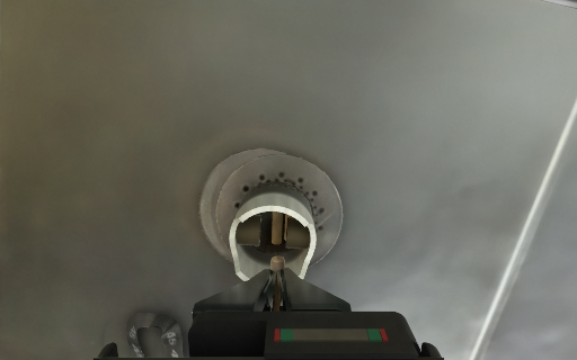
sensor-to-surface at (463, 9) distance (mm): 250
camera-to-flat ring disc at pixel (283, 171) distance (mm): 276
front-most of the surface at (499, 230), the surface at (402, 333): surface at (402, 333)
